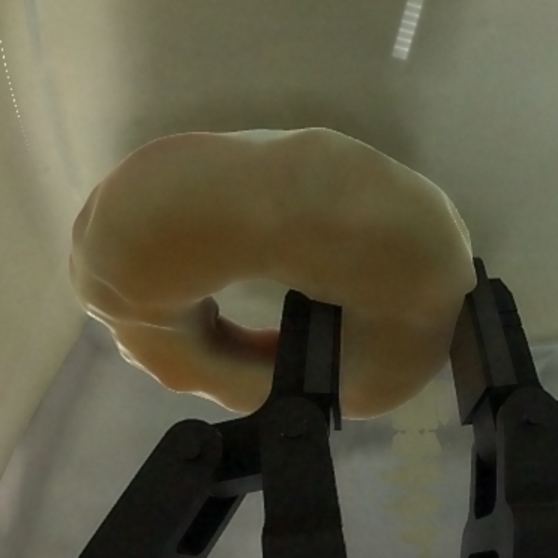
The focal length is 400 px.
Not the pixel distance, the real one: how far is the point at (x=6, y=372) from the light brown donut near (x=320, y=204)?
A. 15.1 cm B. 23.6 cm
A.
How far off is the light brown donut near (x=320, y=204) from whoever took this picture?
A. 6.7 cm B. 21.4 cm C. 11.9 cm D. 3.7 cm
A.
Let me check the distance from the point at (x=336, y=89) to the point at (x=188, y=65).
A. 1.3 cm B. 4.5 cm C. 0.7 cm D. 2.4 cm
B.
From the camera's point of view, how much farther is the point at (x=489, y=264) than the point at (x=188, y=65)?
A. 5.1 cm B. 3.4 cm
B.
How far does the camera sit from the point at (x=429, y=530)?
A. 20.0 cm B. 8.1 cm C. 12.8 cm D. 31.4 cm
C.
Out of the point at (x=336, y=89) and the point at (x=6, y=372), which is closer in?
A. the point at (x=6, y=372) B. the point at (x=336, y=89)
B.
